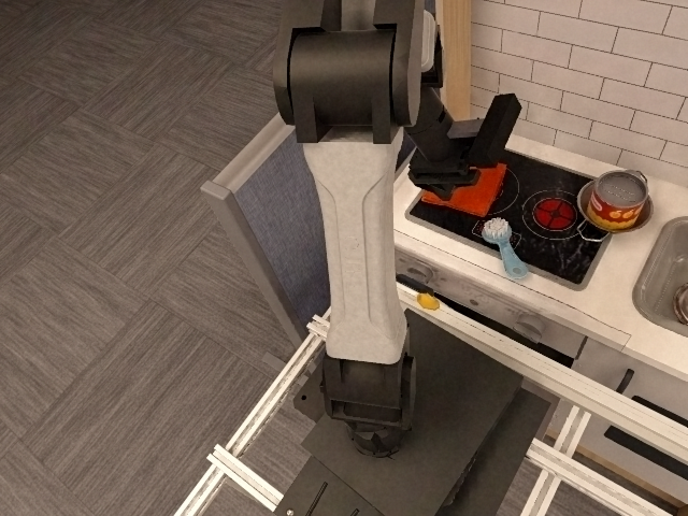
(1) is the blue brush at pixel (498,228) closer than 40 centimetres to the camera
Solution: No
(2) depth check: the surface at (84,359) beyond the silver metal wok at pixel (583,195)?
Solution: Yes
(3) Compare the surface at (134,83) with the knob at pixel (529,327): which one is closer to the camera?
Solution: The knob at pixel (529,327)
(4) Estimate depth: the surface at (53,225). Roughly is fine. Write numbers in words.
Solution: One hundred eighty-nine centimetres
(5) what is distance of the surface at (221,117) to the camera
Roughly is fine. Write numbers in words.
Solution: Two hundred six centimetres
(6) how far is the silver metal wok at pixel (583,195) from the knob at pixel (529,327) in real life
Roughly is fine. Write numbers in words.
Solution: Twenty centimetres
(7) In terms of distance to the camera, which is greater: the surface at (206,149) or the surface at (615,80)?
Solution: The surface at (206,149)
